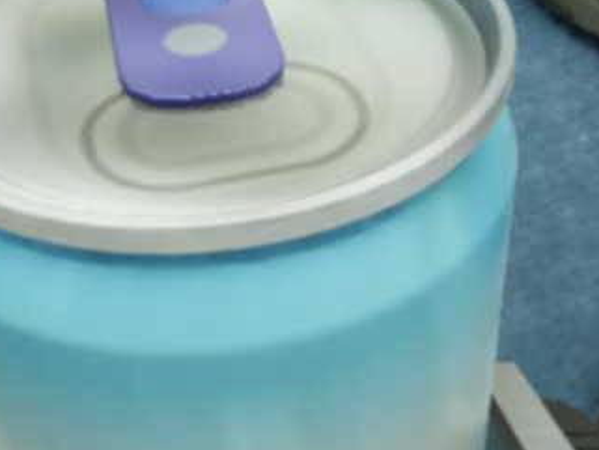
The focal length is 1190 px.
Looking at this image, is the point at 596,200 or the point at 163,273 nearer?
the point at 163,273

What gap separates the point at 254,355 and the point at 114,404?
0.48 inches

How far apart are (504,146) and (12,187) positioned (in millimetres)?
41

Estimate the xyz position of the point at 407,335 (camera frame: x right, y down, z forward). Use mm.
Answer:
(8, 9, 93)

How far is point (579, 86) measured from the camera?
478mm

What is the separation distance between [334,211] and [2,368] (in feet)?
0.101

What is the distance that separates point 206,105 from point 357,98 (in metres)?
0.012

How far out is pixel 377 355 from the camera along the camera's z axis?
3.65 inches

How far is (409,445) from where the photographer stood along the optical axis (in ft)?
0.336

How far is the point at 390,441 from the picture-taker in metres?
0.100

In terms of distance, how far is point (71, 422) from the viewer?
9.4 cm

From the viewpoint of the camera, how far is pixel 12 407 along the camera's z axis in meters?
0.097

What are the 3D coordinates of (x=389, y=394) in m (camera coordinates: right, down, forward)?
(0.007, 0.014, 0.096)

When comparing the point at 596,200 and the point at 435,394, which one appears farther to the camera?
the point at 596,200

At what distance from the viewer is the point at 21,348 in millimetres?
91

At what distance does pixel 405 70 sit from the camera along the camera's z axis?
0.100 meters

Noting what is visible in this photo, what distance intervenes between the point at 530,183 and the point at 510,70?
0.366 meters

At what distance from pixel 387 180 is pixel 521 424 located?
2.15 inches

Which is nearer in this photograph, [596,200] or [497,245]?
[497,245]

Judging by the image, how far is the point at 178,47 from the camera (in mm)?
101

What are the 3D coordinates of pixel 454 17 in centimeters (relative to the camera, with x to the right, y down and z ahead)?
(1.4, -1.8, 10.7)
